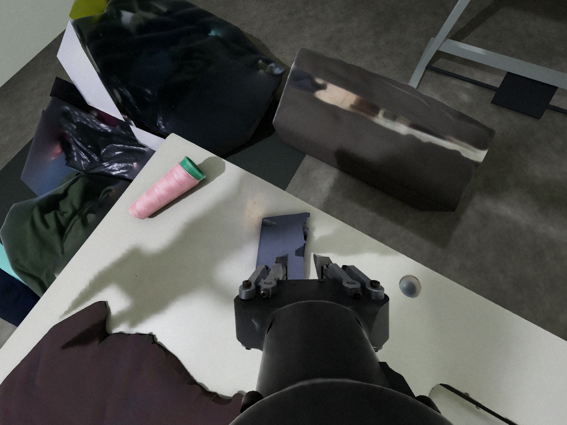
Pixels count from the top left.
(1) From the jaws, how far left or right is the pink thread cone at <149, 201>?
Solution: left: 20.4 cm
(2) How far away along the pointing direction is the pink thread cone from the gripper fingertips?
Solution: around 2.2 cm
(3) Is the spot at <332, 244> inside 2 cm of the manipulator's finger tips?
Solution: no
(4) Tell me how to nudge the arm so it's aiming right at the spot at <349, 259>.
Solution: right: 6.4 cm, down: 1.0 cm
(5) Check whether the spot at <199, 274> lies right of the TCP.
Solution: no
